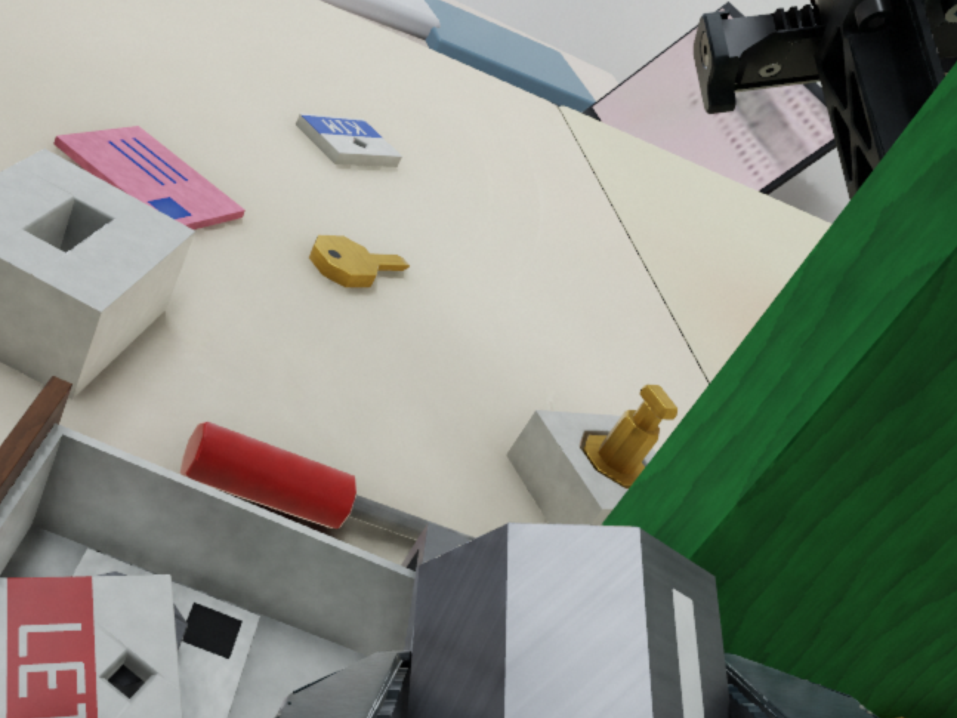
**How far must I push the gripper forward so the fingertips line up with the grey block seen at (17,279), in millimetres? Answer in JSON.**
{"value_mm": 198}

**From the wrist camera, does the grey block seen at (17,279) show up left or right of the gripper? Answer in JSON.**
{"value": "left"}

